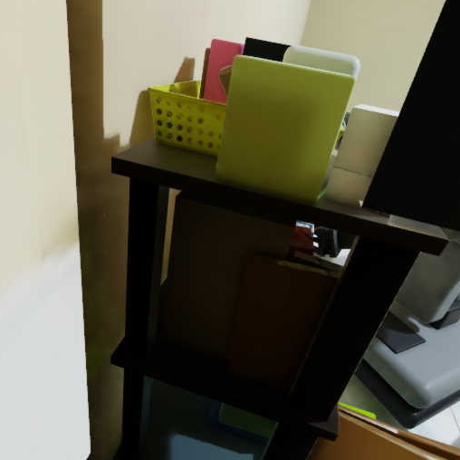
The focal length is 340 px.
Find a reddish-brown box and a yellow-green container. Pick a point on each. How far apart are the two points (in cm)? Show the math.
Reddish-brown box: pixel (278, 300), depth ≈ 49.3 cm
Yellow-green container: pixel (265, 144), depth ≈ 36.3 cm
Offset across the image ≈ 19.2 cm
Depth offset = 49.3 - 36.3 = 13.0 cm
Distance = √(offset across the image² + depth offset²) = √(19.2² + 13.0²) = 23.2 cm
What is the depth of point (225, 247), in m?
0.51
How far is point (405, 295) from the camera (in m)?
1.09
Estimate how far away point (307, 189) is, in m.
0.37
